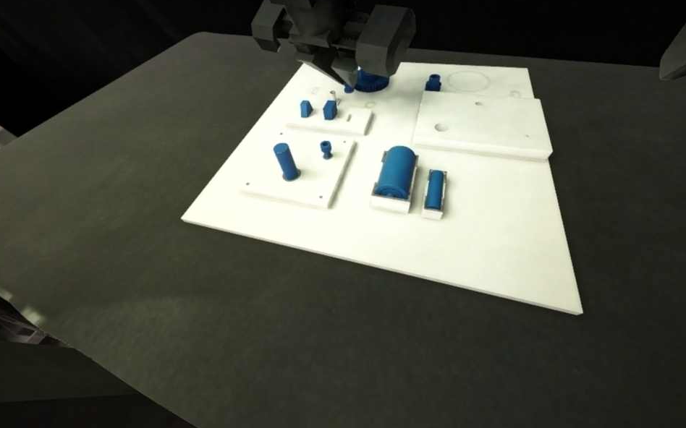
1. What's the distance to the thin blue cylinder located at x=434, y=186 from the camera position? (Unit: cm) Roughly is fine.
24
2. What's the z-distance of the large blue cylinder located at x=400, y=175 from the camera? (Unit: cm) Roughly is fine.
23
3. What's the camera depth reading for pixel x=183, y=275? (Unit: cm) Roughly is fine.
25
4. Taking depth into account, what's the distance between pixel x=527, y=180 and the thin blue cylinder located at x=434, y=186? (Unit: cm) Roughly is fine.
11
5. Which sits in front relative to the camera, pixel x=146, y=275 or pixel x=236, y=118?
pixel x=146, y=275
